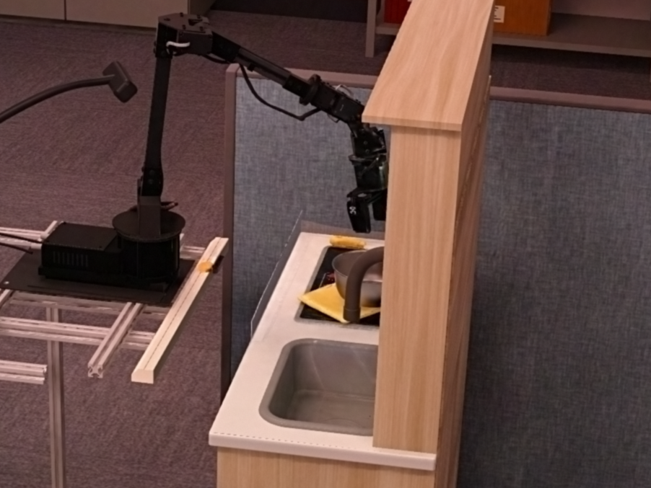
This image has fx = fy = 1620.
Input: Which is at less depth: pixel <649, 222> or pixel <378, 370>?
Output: Looking at pixel <649, 222> and pixel <378, 370>, the camera sits closer to pixel <378, 370>.
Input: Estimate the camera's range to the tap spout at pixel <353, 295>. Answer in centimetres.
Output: The distance from the camera to the tap spout at pixel <353, 295> is 214 centimeters.
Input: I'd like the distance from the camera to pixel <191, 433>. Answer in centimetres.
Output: From where the picture was taken, pixel <191, 433> is about 328 centimeters away.
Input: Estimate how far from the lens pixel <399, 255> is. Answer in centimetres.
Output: The depth of pixel <399, 255> is 189 centimeters.
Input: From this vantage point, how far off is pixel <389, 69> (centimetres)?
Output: The camera depth at pixel <389, 69> is 199 centimeters.
